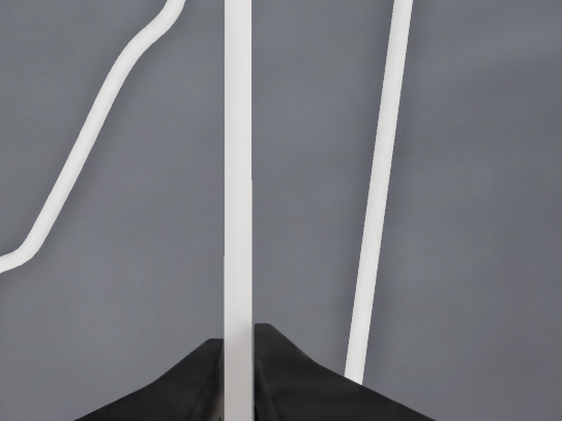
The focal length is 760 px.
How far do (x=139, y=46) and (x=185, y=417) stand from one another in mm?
158

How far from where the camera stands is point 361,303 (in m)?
0.200

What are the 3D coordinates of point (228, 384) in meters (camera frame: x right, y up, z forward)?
(-0.009, -0.029, 0.128)

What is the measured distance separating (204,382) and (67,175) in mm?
139

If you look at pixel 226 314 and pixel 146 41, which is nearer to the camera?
pixel 226 314

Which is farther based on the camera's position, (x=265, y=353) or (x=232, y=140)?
(x=232, y=140)

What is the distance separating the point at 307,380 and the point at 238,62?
0.063m

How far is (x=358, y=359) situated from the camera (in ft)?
0.654

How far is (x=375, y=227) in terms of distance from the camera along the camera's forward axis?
200 millimetres

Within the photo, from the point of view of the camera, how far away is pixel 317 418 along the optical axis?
72 millimetres

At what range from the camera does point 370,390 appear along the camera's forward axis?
0.273ft

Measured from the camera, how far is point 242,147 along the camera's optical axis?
0.130 meters

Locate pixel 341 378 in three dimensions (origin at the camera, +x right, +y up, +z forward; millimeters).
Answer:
(7, -19, 89)

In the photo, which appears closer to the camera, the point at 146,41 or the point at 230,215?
the point at 230,215

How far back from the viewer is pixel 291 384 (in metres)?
0.086

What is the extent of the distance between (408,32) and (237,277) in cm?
10.4

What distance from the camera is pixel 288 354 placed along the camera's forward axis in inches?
4.04
